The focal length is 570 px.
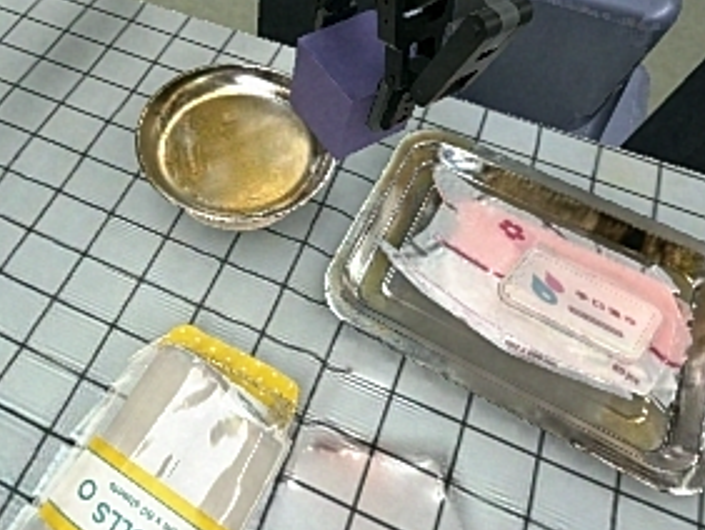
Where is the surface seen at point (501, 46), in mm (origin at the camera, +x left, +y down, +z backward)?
(-57, -90, -241)

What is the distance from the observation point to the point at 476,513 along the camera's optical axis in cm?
38.4

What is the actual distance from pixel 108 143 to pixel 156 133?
0.086m

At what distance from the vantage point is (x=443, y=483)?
38.7cm

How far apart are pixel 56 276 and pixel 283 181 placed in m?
0.180

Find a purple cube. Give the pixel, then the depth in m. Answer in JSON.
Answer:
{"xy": [336, 71], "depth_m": 0.292}

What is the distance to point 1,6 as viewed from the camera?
482mm

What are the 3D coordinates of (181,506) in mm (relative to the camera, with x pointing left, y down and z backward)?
(94, 124, -302)

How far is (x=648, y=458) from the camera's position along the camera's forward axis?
41.1cm

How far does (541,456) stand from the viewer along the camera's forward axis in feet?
1.337

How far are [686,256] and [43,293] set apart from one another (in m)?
0.472

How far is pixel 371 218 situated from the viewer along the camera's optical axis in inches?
17.23

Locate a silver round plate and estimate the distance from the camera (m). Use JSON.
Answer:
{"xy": [253, 131], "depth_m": 0.403}

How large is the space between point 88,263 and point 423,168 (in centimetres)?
27.7

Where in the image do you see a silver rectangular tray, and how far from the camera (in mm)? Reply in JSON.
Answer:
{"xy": [663, 466], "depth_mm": 406}

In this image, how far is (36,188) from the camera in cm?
41.2

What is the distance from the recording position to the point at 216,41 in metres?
0.509
